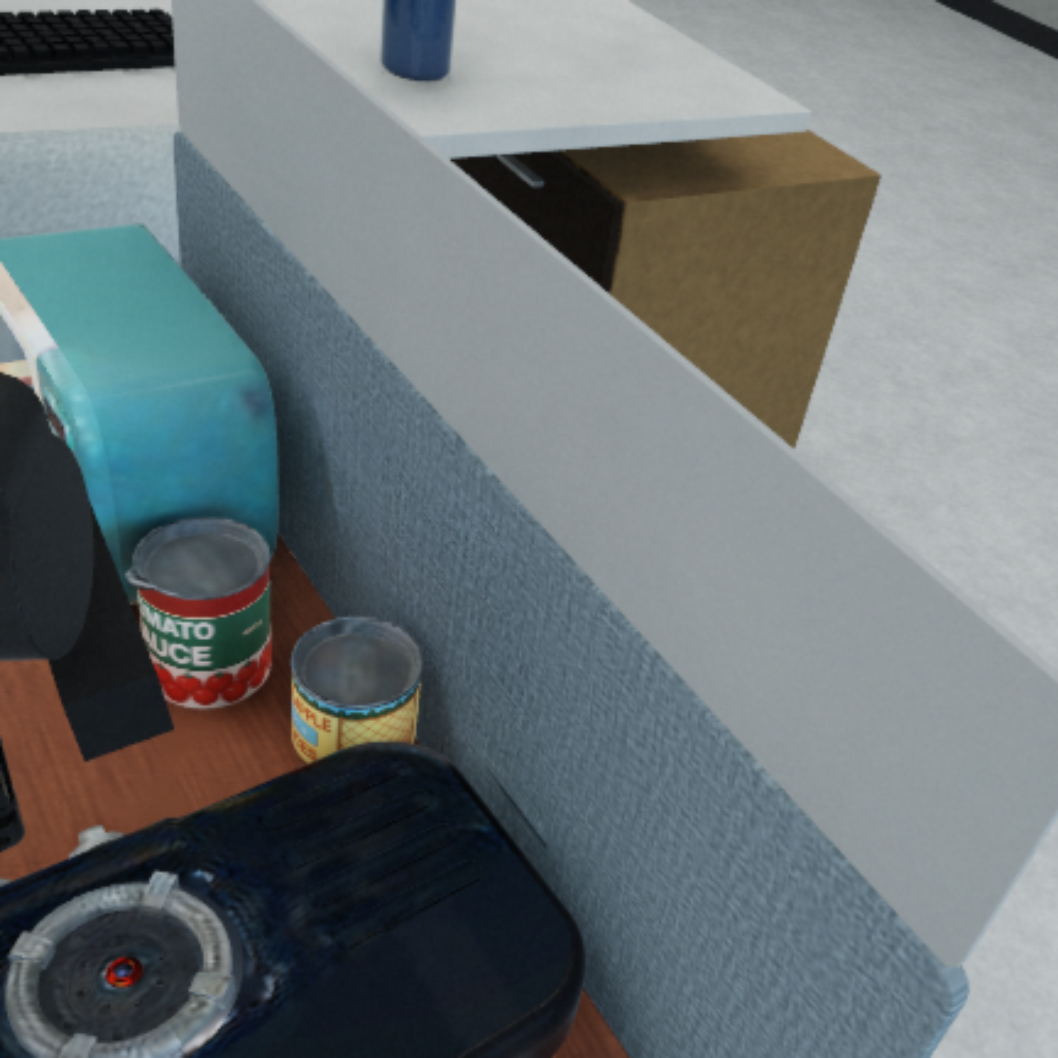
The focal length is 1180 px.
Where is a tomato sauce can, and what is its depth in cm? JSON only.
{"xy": [219, 650], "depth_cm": 61.3}
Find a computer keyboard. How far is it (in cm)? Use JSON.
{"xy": [23, 35], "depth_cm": 117.4}
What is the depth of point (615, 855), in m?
0.521
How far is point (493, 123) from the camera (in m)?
1.292
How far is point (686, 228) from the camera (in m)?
1.586
